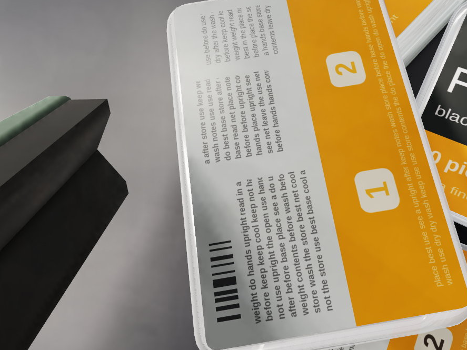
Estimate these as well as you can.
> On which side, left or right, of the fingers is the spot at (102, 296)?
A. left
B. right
A.
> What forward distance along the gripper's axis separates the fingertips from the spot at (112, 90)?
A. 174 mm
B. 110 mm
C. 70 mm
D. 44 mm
C.
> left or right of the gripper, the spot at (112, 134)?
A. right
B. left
B.
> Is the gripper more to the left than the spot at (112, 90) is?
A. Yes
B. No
B.
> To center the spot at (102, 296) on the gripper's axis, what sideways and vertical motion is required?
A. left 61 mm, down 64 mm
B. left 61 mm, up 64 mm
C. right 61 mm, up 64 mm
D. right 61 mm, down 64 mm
A.
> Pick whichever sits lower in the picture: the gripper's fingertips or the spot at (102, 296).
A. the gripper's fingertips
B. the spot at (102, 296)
B.
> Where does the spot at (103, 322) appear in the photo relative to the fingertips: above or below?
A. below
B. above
A.
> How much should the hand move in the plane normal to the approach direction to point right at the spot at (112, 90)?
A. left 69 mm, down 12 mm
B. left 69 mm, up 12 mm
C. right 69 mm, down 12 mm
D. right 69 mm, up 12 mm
A.
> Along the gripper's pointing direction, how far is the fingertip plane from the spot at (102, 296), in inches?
0.4 in.
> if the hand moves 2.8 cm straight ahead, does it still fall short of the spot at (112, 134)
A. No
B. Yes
B.
